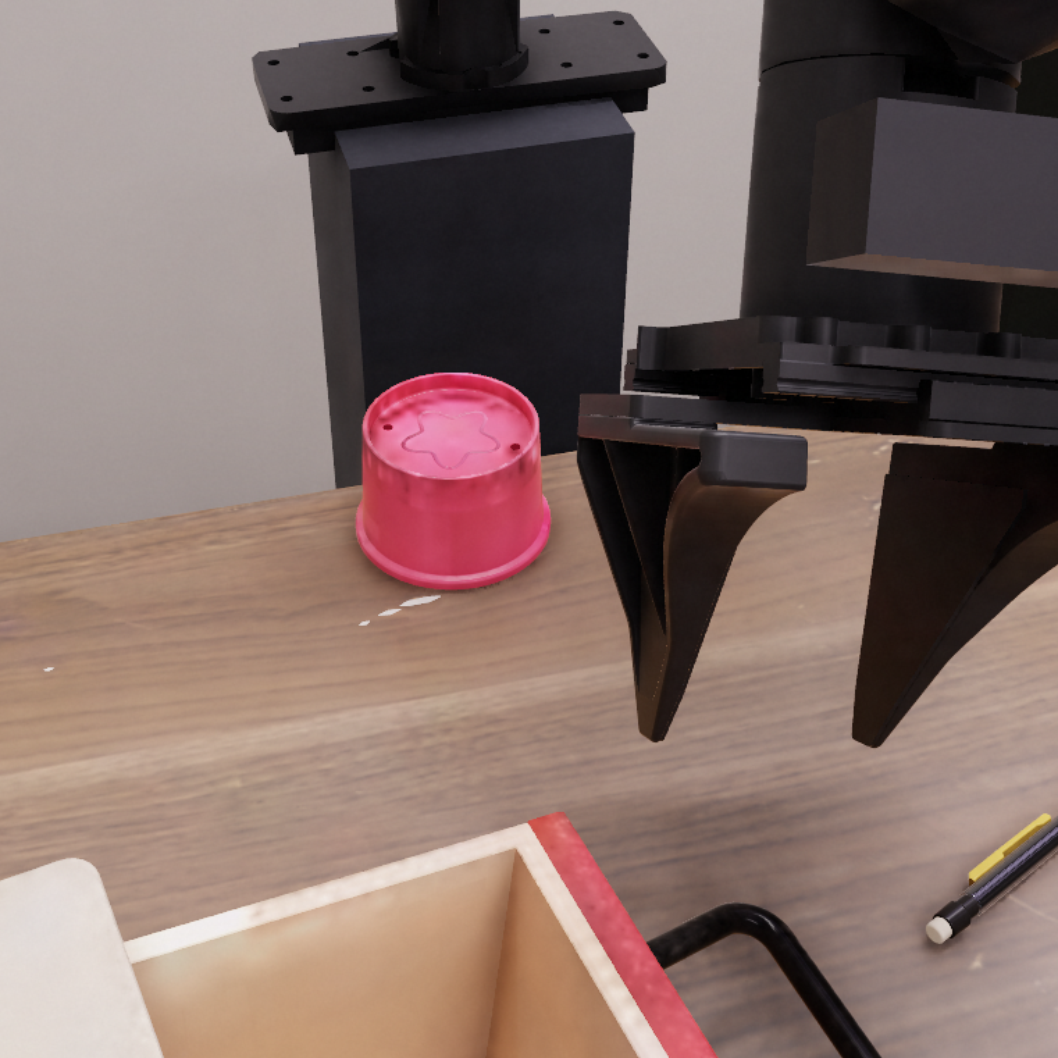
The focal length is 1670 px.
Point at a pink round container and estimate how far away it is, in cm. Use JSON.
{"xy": [434, 430], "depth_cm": 56.1}
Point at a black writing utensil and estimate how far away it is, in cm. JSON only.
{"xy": [1036, 840], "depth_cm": 46.9}
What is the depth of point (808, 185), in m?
0.353
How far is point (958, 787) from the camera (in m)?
0.494
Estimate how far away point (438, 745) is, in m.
0.506
